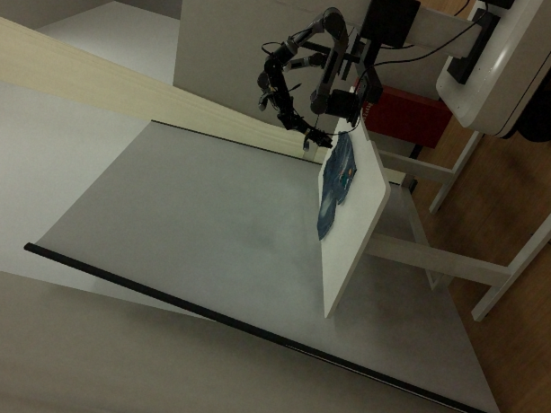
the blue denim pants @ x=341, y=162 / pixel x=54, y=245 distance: 1.3m
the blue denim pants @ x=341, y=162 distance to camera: 2.0m
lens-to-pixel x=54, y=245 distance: 1.6m
